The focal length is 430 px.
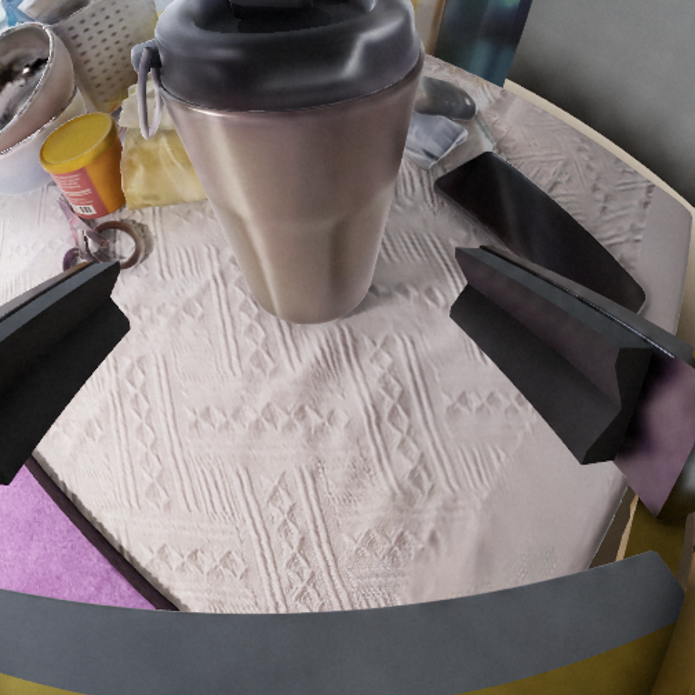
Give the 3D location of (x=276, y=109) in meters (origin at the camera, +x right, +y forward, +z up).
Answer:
(-0.017, 0.102, 0.064)

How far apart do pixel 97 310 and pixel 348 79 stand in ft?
0.293

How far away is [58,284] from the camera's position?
8.1 centimetres

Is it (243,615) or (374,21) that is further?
(374,21)

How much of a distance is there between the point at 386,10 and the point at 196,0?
0.063 metres

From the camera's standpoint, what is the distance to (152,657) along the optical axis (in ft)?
0.046

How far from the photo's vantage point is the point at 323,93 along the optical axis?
0.100 m

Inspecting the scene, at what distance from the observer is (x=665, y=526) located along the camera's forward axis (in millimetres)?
49

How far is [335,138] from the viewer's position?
4.50 inches

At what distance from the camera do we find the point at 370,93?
10.6cm

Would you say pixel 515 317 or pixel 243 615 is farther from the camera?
pixel 515 317

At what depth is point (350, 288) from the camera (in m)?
0.215

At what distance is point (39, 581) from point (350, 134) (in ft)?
0.856

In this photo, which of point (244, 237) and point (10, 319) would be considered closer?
point (10, 319)

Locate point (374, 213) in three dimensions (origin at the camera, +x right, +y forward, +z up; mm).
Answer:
(11, 165, 53)

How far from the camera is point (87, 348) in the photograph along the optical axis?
85mm

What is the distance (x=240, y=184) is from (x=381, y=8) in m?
0.072
